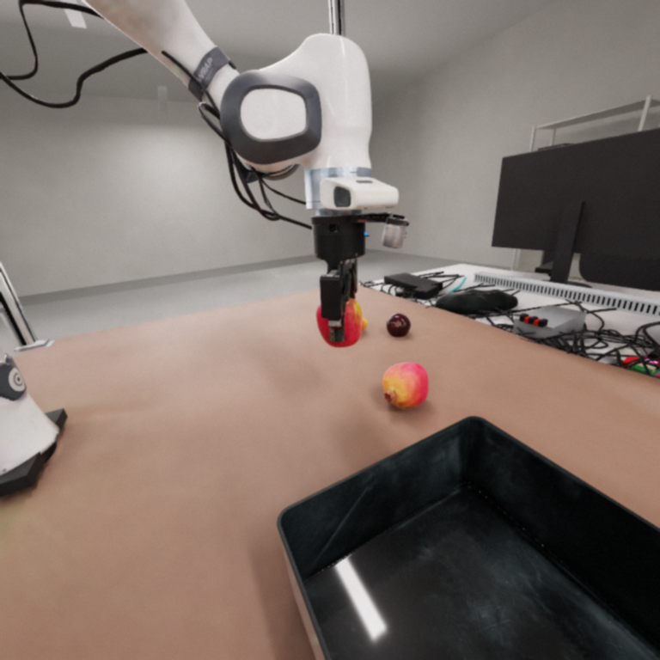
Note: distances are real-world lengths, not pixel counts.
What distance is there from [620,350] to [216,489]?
84.9cm

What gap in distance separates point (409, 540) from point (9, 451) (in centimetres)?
52.7

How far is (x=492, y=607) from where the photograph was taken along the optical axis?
254 millimetres

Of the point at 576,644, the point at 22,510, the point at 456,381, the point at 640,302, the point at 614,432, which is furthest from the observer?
the point at 640,302

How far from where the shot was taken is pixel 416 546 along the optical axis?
30.3cm

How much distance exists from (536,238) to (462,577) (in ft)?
4.12

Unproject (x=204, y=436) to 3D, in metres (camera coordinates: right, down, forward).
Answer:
(-0.203, 0.173, 0.485)

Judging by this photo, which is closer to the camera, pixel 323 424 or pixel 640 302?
pixel 323 424

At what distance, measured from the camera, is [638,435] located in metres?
0.42

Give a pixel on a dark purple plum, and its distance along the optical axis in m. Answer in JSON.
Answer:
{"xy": [400, 329], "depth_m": 0.775}

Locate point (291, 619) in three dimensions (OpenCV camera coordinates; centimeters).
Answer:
(-3.3, 25.0, 26.0)

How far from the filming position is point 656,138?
0.83 meters

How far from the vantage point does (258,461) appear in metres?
0.43

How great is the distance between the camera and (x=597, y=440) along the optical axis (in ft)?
1.38

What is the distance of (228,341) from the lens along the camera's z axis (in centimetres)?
84.8

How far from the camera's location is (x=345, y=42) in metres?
0.32

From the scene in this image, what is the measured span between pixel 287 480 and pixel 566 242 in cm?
122.1

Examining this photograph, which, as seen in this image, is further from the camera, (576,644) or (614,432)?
(614,432)

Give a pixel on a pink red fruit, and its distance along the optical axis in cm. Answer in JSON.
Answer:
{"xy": [409, 392], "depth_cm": 47.9}

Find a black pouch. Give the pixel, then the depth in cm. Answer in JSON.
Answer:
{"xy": [463, 298], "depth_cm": 94.3}
